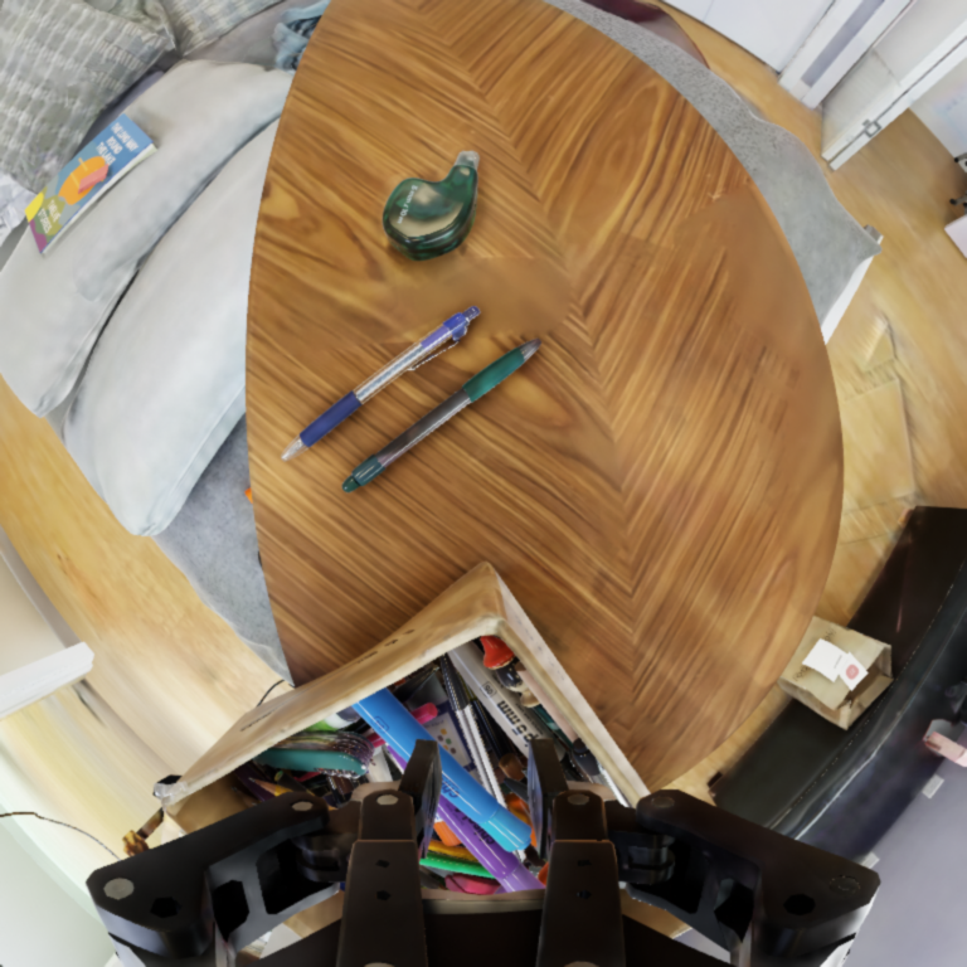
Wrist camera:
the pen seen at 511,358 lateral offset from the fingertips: 0.6 inches to the right.
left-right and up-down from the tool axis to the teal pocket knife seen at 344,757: 2.6 inches to the left; 1.3 inches down.
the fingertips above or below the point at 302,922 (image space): Above.
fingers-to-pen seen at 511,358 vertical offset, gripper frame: 6.7 inches up.
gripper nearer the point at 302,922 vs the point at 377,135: The point at 302,922.
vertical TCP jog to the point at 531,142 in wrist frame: 13.0 inches up.
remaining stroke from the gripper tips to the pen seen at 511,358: 4.1 inches.
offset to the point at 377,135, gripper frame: 2.9 inches to the left; 13.3 inches up; 3.6 inches forward.
